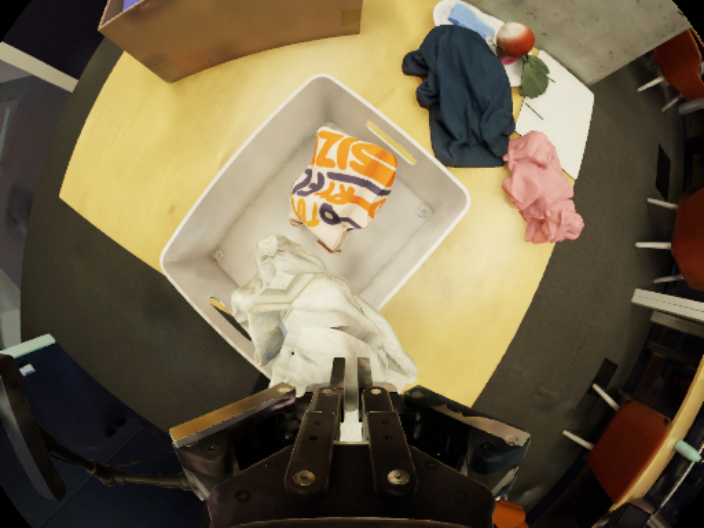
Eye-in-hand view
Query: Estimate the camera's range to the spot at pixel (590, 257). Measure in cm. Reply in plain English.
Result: 126.0 cm.
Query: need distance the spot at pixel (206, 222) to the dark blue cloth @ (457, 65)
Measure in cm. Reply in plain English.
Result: Estimated: 54.3 cm.
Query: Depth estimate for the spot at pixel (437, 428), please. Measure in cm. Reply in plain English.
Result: The camera is 10.8 cm from the spot at pixel (437, 428).
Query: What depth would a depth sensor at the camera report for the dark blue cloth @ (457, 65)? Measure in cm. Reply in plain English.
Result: 43.7 cm from the camera.
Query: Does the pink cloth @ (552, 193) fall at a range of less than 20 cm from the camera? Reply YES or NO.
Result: NO
